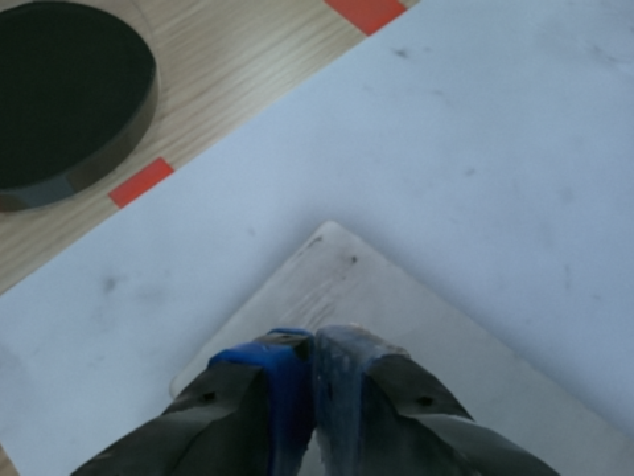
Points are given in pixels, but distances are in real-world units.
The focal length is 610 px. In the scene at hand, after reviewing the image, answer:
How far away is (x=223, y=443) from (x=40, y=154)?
14.0 cm

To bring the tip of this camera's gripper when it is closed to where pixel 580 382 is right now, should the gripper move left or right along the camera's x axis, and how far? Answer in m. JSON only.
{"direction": "right", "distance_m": 0.069}

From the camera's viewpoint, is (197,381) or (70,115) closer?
(197,381)

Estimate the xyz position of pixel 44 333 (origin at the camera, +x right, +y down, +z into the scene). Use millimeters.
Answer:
(-72, 25, 158)

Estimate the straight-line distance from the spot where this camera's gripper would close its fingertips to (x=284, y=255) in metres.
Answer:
0.052

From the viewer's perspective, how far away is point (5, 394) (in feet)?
0.494

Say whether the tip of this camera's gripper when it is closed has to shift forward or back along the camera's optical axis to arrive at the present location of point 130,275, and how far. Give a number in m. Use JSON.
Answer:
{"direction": "forward", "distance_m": 0.045}

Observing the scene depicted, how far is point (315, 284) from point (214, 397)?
75 millimetres

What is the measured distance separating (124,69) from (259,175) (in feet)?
0.198

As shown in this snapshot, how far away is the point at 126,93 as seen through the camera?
19.3 cm

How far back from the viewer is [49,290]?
0.164m

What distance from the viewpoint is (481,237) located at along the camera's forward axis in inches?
6.86

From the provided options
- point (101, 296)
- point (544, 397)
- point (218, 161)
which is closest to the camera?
point (544, 397)

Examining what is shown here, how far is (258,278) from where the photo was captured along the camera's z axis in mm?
167

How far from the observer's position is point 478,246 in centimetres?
17.3

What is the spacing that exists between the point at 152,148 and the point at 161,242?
3.3 centimetres

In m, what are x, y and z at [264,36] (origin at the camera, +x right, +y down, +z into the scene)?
(-0.018, -0.069, 0.208)

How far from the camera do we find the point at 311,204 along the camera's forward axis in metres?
0.178

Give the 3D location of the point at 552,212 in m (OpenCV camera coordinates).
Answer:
(0.069, -0.008, 0.179)

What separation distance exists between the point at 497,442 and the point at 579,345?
4.43 inches

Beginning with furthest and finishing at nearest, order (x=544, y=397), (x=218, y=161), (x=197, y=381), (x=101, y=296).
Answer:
1. (x=218, y=161)
2. (x=101, y=296)
3. (x=544, y=397)
4. (x=197, y=381)

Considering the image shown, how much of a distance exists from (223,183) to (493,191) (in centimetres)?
8.1

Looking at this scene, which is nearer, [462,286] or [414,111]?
[462,286]

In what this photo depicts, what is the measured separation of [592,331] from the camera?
0.162m

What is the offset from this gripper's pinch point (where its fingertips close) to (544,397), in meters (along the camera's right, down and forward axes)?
(0.054, 0.016, 0.020)

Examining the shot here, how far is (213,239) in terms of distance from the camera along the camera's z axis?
17.2 cm
